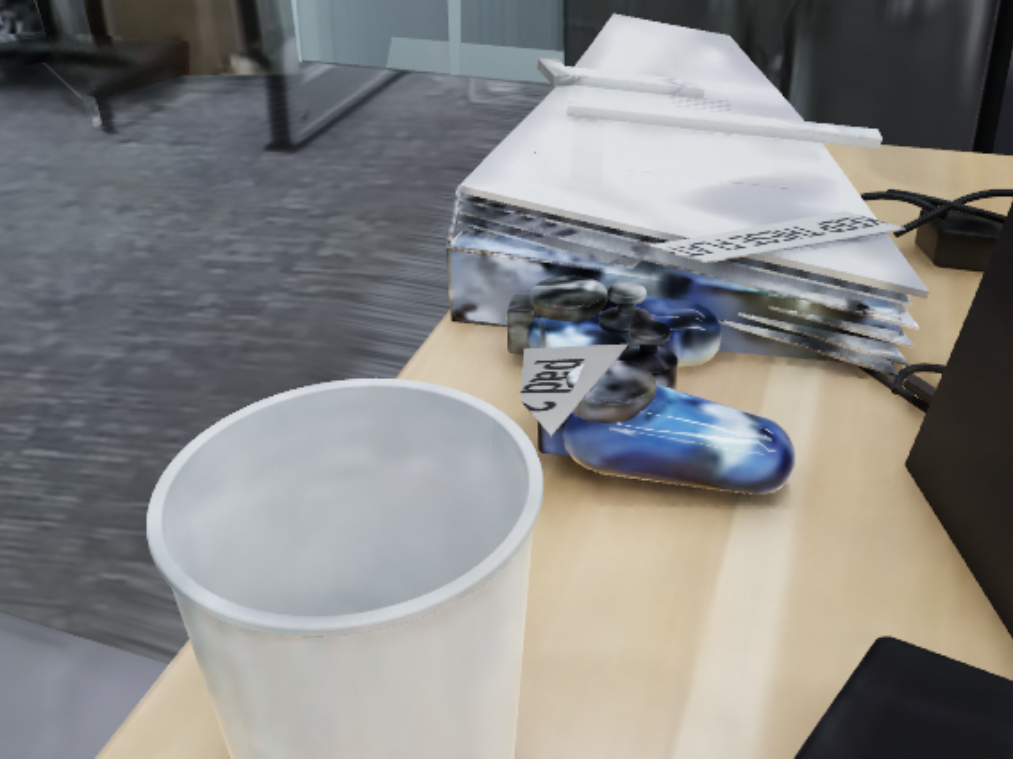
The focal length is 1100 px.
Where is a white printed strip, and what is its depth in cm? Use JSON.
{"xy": [720, 247], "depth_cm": 53.1}
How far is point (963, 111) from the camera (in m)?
1.013
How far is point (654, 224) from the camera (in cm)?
54.9
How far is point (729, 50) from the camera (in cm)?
76.5
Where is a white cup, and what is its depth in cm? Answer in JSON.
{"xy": [390, 529], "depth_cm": 34.6}
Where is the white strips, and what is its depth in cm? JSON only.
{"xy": [669, 118], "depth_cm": 64.4}
